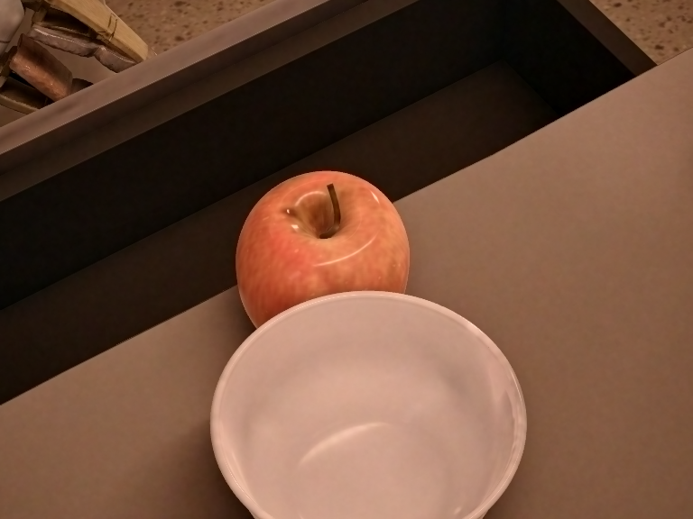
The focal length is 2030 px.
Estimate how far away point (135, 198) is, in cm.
125.2
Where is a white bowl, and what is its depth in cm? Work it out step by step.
Pixel: (345, 400)
Opposite edges: (212, 405), (524, 405)
Size in the image = 524 - 212 = 312 px
Real size ≈ 12.9 cm
Depth = focal length × real size / size in the image = 2030 × 12.9 / 312 = 83.9 cm
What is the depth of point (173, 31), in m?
2.31
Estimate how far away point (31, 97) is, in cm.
127.8
